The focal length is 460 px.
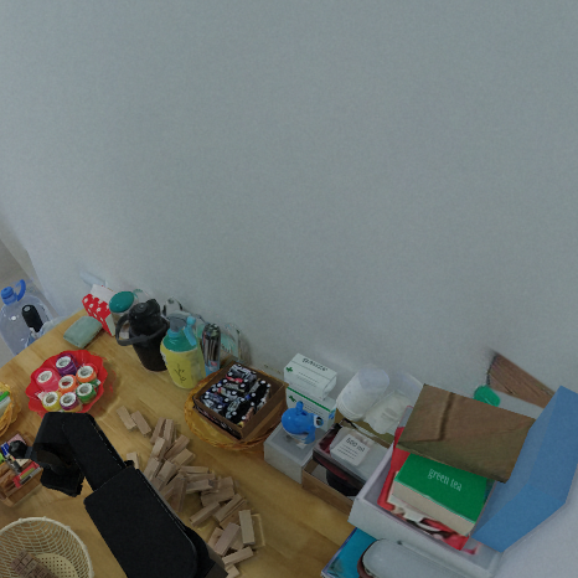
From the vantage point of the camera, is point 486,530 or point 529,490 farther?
point 486,530

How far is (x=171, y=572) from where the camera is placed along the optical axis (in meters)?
0.40

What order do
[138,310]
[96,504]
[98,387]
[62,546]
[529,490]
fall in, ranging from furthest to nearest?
1. [98,387]
2. [138,310]
3. [62,546]
4. [96,504]
5. [529,490]

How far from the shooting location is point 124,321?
3.457 ft

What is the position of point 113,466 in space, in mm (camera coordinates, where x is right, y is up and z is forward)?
(-224, -231, 530)

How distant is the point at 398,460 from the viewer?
0.63 m

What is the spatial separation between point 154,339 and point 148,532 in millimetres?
586

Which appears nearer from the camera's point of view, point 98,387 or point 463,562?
point 463,562

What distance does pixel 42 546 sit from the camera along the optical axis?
27.71 inches

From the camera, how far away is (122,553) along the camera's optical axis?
1.375 feet

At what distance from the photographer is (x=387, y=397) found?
759 millimetres

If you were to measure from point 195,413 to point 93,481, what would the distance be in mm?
434

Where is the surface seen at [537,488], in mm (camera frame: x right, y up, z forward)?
(275, -210, 416)

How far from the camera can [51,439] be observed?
22.77 inches

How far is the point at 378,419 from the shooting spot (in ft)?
2.47

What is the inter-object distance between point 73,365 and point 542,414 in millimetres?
999

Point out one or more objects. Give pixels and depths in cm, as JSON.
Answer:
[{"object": "blue rectangular slab", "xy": [553, 459], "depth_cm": 43.9}, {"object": "tea box", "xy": [457, 489], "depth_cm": 54.7}]

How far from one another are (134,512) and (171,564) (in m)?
0.08
